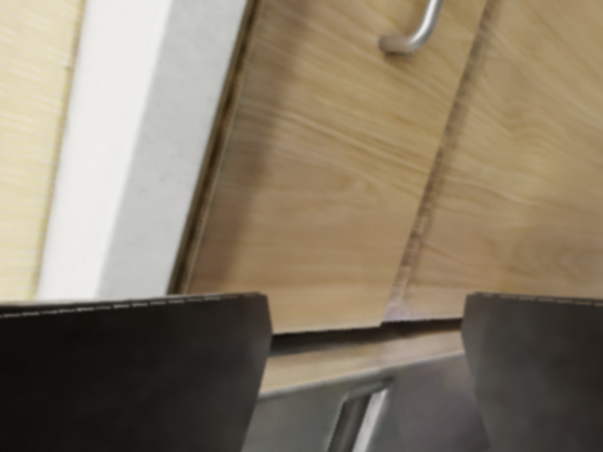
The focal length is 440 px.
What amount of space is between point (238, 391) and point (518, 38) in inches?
13.09

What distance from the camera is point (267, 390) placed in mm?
222

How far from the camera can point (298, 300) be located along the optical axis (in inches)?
10.26

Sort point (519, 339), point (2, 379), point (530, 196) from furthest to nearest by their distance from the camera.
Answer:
point (530, 196)
point (519, 339)
point (2, 379)

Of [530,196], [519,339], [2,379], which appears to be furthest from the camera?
[530,196]

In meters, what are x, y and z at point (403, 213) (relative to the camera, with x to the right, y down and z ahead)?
(0.070, -0.009, 0.286)

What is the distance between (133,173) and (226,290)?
7.9 cm

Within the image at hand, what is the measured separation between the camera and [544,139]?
0.367m

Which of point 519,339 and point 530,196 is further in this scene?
point 530,196

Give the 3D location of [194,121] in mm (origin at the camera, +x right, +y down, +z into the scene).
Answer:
(-42, -44, 187)

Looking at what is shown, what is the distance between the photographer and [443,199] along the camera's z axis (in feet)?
1.031

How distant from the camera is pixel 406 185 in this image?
0.280 metres

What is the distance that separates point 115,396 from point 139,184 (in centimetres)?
15.4

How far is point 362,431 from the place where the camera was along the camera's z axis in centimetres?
29.5

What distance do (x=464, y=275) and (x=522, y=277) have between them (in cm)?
10.8

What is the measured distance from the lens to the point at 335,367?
260 mm

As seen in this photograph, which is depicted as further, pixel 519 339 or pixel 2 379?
pixel 519 339

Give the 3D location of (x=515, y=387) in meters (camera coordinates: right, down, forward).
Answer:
(0.030, 0.023, 0.059)

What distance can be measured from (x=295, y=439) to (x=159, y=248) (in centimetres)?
13.0

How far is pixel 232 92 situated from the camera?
20.2 centimetres

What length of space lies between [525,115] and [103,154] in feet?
1.019

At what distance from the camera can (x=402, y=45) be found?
21.7 centimetres
